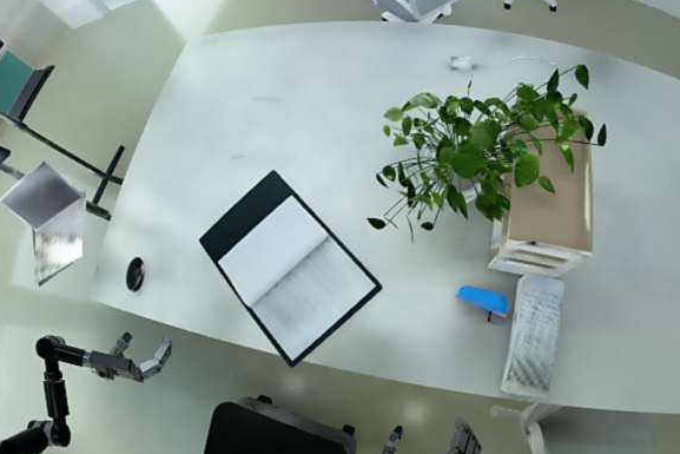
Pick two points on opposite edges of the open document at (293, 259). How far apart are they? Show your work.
Actual span ≈ 31.7 cm
Edges: (243, 305), (328, 228)
Span in the image = √((328 - 243)² + (305 - 228)²) = 115 px
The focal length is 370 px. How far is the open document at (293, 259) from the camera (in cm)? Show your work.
Depth = focal length × actual span / span in the image = 370 × 31.7 / 115 = 102.0 cm
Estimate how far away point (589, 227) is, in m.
0.62
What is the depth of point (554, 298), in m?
0.79
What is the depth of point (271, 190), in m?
1.08
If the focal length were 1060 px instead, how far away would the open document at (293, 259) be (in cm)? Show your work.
Depth = focal length × actual span / span in the image = 1060 × 31.7 / 115 = 292.2 cm
